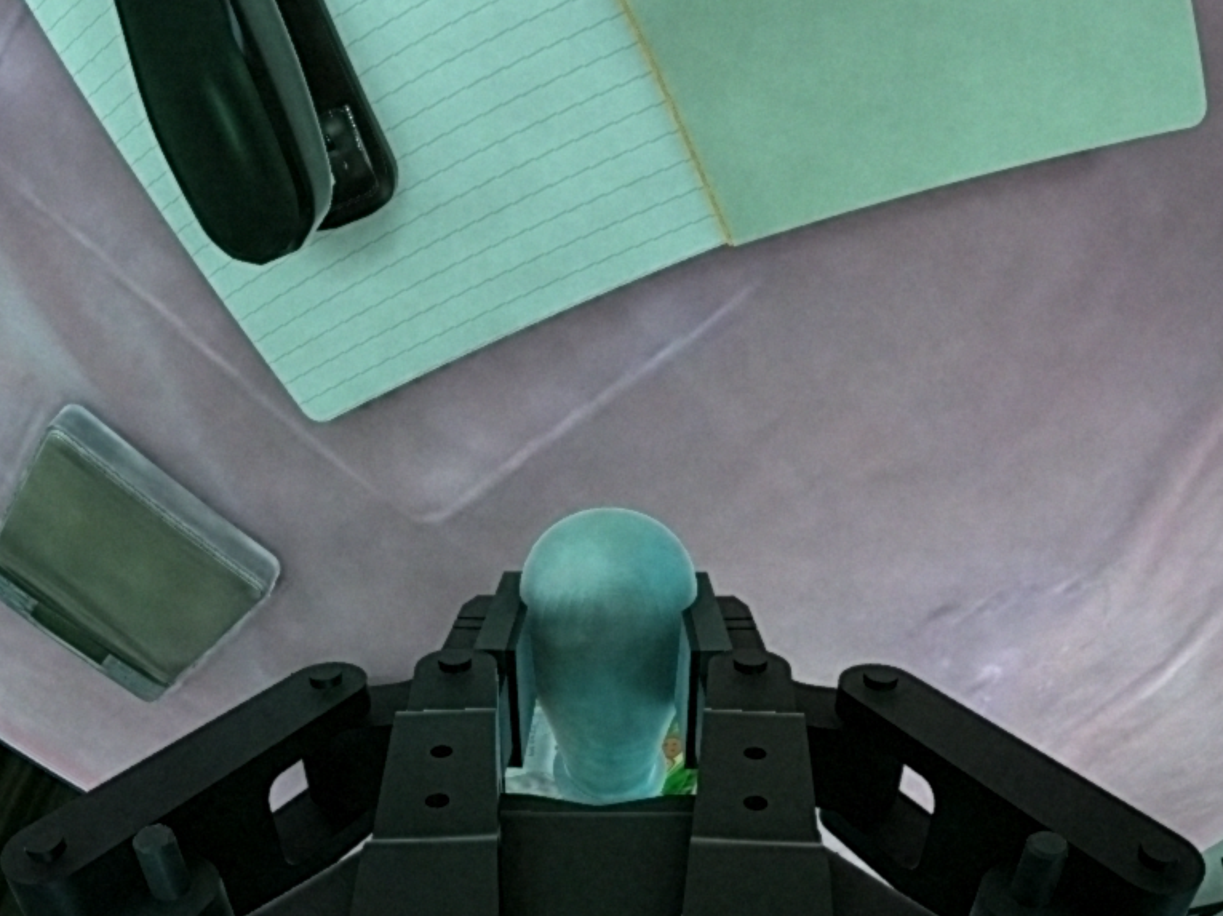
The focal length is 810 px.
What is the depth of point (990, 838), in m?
0.082
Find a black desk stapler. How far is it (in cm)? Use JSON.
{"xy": [232, 23], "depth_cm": 11.9}
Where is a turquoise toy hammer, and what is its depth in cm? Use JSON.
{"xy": [590, 576], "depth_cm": 13.1}
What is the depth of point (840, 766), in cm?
10.7
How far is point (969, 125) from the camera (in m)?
0.166
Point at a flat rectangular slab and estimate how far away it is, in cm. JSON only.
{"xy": [101, 557], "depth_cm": 28.0}
